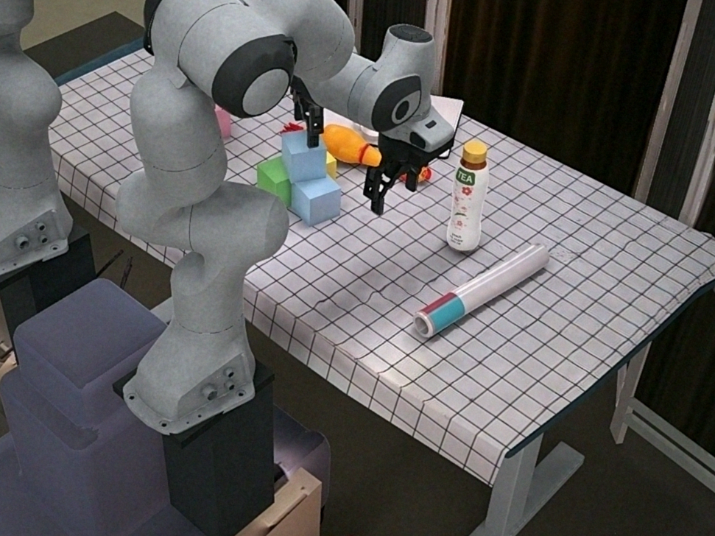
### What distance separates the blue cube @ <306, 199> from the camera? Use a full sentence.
In this image, the depth of the blue cube @ <306, 199> is roughly 6.7 ft.

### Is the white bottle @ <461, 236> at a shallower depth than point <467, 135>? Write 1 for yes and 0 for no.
1

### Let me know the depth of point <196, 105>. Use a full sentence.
In camera coordinates, point <196, 105> has a depth of 4.2 ft.

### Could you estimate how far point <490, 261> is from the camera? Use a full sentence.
The estimated depth of point <490, 261> from the camera is 6.6 ft.

